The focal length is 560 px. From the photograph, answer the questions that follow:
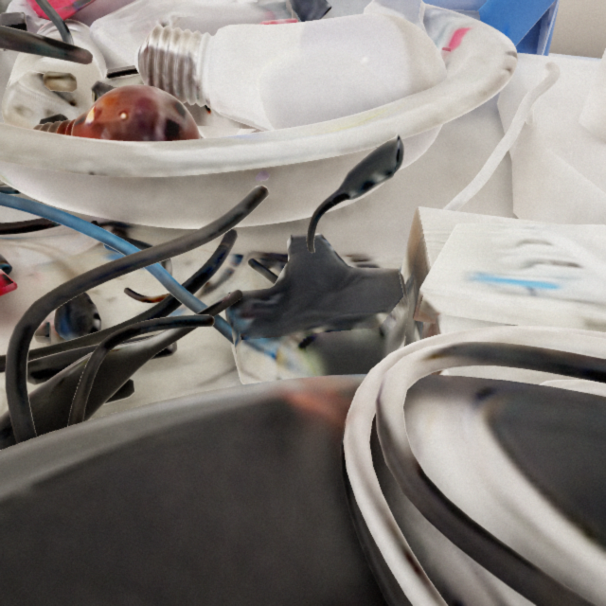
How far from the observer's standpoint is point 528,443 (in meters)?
0.091

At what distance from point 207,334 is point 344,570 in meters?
0.107

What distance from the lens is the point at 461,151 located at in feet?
1.052

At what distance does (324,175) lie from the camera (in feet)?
0.691

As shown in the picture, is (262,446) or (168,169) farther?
(168,169)

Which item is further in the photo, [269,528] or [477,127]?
[477,127]

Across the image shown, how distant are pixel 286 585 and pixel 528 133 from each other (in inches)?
9.64

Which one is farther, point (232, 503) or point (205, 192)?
point (205, 192)

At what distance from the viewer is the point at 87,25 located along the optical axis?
0.333 m

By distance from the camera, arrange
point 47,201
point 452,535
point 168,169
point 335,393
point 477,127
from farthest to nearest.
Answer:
1. point 477,127
2. point 47,201
3. point 168,169
4. point 335,393
5. point 452,535

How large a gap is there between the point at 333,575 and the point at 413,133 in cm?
14.5

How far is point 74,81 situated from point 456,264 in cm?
17.1

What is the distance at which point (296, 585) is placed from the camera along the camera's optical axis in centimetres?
7.8

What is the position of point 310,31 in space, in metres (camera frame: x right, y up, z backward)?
(0.003, 0.100, -0.209)

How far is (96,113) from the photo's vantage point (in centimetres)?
20.2

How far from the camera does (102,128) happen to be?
0.199m

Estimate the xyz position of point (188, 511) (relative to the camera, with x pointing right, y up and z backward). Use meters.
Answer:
(-0.016, -0.030, -0.080)

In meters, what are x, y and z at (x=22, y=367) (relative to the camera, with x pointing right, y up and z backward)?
(-0.049, -0.011, -0.097)

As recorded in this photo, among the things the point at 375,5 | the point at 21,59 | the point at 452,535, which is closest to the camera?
the point at 452,535

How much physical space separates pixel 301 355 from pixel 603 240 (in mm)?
94

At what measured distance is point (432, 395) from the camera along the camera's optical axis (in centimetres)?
9.7

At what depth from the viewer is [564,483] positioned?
0.290 ft

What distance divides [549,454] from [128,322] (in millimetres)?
122
